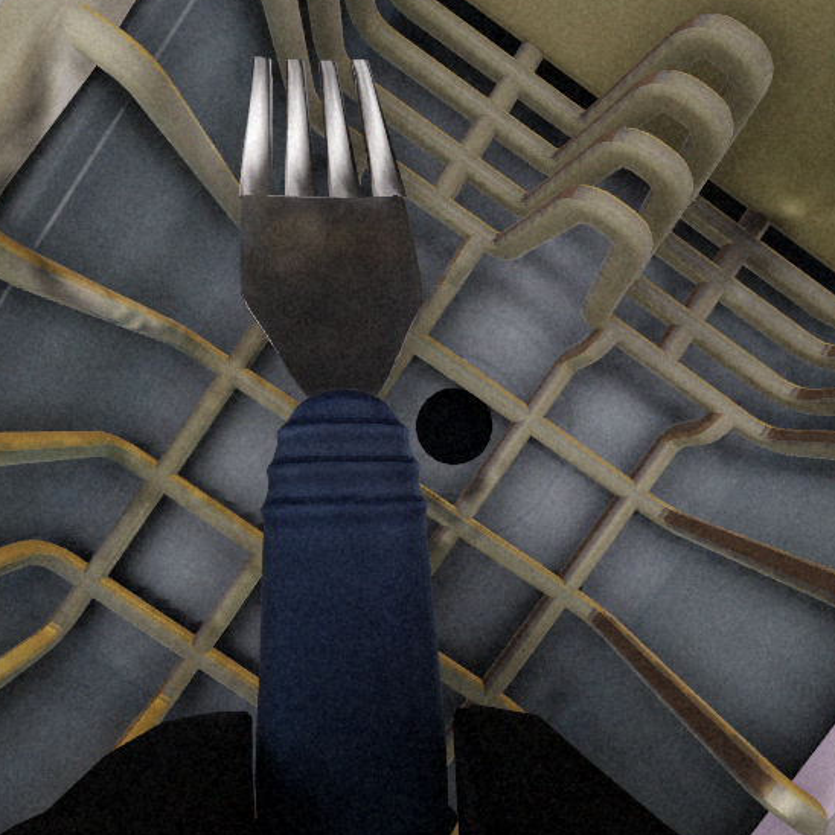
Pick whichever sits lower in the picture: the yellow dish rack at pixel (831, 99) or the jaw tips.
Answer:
the jaw tips
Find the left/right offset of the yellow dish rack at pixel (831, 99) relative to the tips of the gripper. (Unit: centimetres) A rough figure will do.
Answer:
right 6
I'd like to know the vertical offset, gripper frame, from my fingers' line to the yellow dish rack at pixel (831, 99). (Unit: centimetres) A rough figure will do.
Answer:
up 9
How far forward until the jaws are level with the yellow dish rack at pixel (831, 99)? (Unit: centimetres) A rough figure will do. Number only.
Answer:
1
